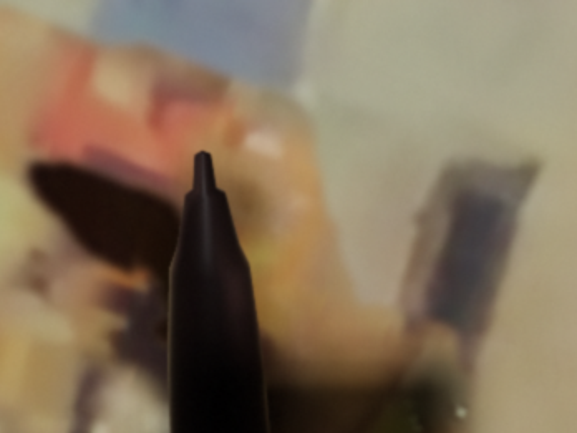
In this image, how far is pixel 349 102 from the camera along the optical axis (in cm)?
12.4

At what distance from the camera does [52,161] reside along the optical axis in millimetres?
128

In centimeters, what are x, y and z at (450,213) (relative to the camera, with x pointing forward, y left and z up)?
(12.7, -1.6, 0.0)

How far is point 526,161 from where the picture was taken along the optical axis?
0.408 feet

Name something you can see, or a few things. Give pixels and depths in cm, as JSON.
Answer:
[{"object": "black marker pen", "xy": [229, 418], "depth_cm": 12.4}]

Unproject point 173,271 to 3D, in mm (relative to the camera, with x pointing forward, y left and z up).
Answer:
(123, 11, -5)

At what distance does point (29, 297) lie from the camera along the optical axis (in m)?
0.13

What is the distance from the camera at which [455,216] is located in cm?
12.7

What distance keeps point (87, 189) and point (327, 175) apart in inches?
0.96

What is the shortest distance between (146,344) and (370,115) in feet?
0.11

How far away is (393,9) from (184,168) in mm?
26

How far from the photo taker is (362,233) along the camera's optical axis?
0.421ft

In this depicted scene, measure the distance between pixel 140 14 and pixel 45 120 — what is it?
1.5cm

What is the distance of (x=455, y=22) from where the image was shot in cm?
12.0

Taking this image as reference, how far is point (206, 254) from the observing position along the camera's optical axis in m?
0.12
